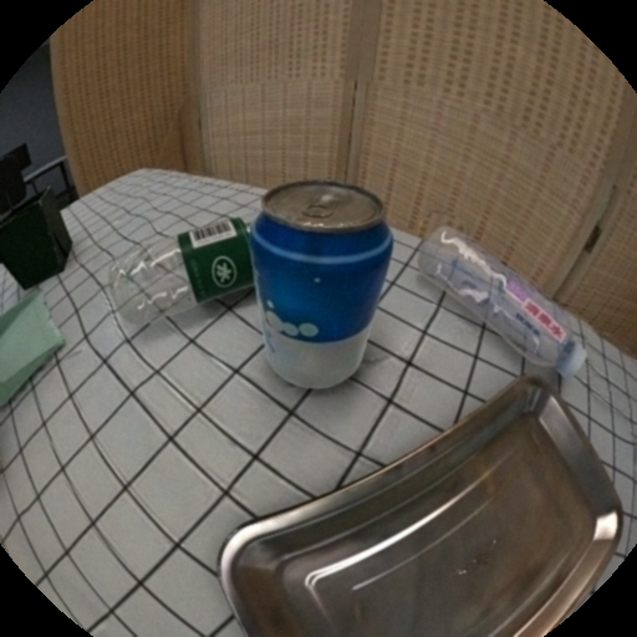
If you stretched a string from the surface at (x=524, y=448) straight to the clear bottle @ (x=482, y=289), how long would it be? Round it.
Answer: 13 cm
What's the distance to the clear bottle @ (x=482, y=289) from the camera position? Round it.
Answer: 19 cm
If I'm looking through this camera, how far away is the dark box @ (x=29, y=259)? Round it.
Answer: 20 cm
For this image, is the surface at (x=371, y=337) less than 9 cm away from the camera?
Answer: no
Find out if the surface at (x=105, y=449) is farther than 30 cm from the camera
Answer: no
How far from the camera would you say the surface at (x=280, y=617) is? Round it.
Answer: 7 cm
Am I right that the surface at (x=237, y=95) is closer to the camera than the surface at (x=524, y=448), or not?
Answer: no
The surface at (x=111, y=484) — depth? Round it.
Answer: 11 cm
